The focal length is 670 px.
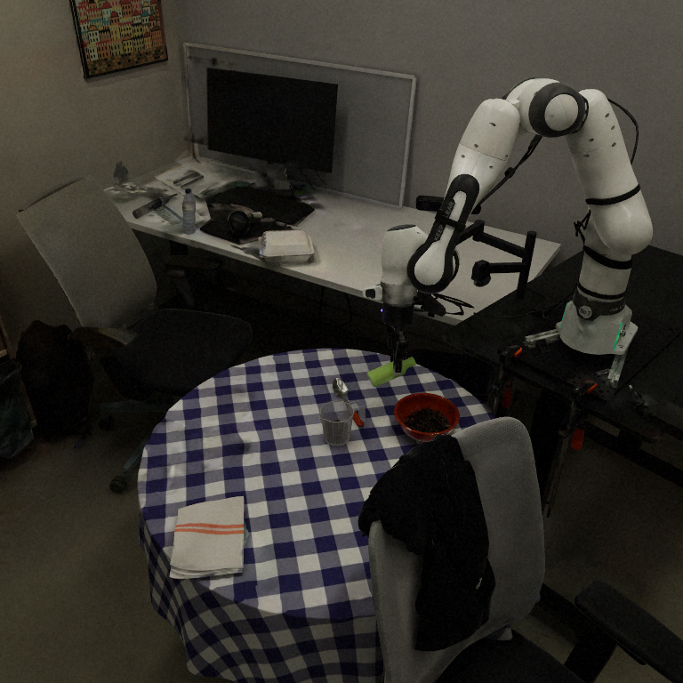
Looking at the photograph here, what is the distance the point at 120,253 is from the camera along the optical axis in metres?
2.51

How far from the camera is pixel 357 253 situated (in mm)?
2541

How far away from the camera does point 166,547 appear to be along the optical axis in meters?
1.38

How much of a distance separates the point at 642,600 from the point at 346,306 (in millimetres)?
1879

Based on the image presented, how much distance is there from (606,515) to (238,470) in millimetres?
1540

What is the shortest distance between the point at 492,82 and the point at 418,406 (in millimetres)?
1427

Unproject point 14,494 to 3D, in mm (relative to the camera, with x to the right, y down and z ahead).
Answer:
(-1213, 569, 2473)

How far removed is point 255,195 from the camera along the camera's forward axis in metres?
3.00

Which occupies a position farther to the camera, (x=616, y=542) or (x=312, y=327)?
(x=312, y=327)

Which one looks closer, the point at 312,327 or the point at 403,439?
the point at 403,439

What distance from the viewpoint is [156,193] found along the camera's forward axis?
9.878 ft

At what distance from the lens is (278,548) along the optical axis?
1.39 metres

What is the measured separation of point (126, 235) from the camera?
2538 millimetres

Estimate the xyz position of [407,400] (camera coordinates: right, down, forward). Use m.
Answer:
(0.172, 0.154, 1.730)

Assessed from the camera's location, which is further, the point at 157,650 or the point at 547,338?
the point at 157,650

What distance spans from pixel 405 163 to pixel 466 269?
63.1cm

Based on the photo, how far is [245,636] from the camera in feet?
4.35
